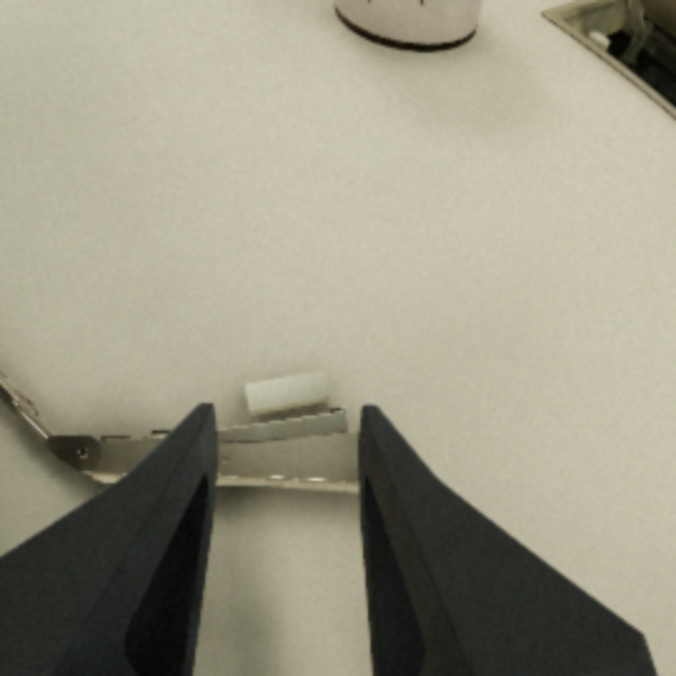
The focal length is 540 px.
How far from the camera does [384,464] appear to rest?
0.275 feet

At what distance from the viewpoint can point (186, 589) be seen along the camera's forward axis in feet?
0.295

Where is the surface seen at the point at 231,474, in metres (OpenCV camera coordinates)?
(-0.029, 0.038, 0.144)

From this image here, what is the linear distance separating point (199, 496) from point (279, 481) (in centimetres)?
4.8

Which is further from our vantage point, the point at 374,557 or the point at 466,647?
the point at 374,557

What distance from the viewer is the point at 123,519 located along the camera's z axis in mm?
64

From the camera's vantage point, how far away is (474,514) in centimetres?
6.9

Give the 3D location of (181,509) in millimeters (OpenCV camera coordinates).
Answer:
(-24, 28, 82)

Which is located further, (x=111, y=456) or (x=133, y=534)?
(x=111, y=456)

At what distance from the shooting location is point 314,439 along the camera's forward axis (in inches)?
5.87

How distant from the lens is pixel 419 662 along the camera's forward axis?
0.085 m

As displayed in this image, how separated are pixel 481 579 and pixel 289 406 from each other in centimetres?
11.6

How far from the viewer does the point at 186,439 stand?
9.0 cm

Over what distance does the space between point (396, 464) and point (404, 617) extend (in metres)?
0.032

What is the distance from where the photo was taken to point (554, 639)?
0.147 feet

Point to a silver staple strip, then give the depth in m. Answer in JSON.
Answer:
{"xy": [284, 396], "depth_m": 0.165}

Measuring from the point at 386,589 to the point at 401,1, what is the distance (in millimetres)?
245
